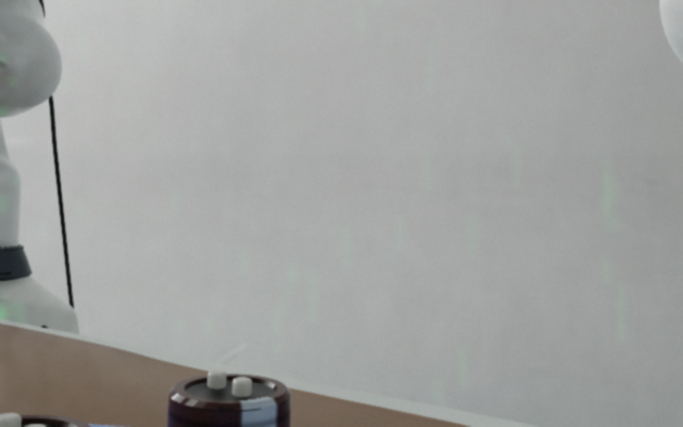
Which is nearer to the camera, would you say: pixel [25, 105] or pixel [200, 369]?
pixel [200, 369]
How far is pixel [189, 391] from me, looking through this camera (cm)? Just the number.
17.2
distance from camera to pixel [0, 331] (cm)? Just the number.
49.2
